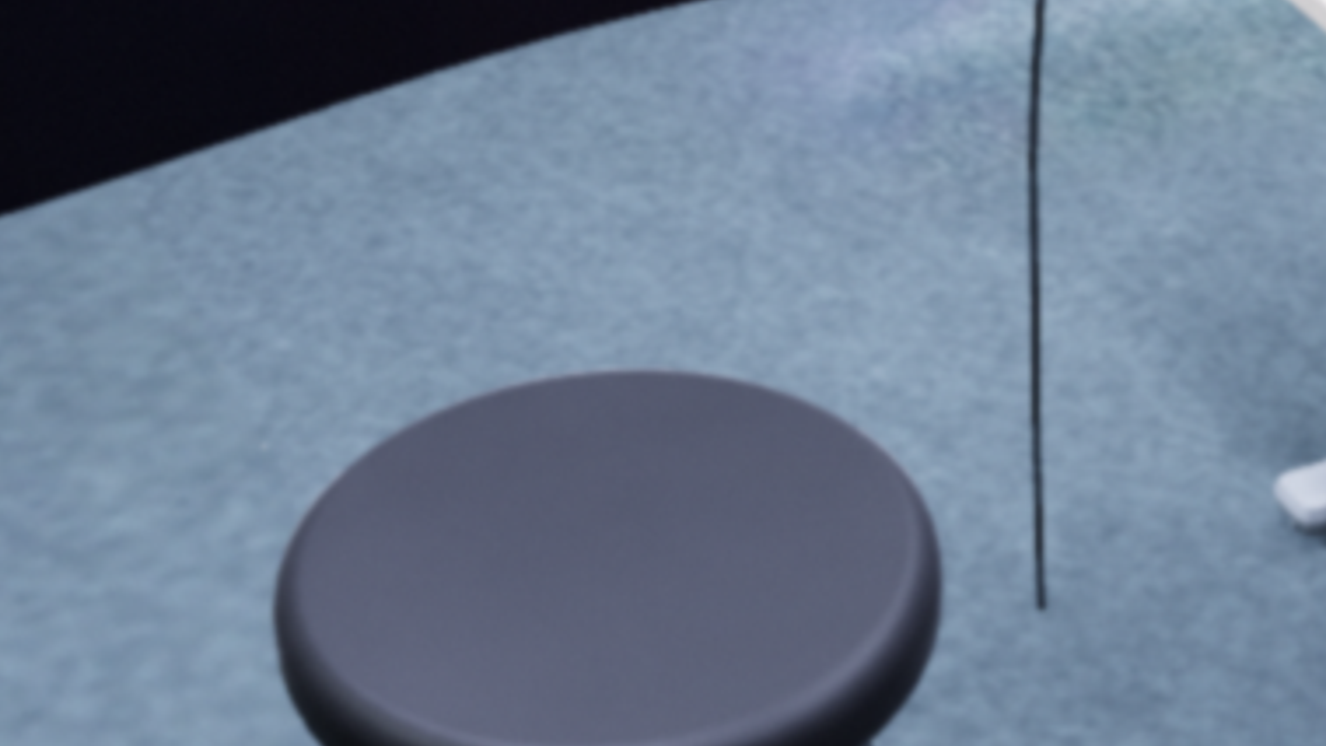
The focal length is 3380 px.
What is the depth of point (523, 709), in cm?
162.3
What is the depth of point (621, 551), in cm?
172.0
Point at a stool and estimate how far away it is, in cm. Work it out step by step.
Position in the image: (425, 646)
Edge pixels: (318, 742), (902, 707)
Size in pixels = √((902 - 318)² + (742 - 707)²) = 585 px
Real size ≈ 28.5 cm
Depth = focal length × real size / size in pixels = 3380 × 28.5 / 585 = 164.7 cm
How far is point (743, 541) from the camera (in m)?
1.728
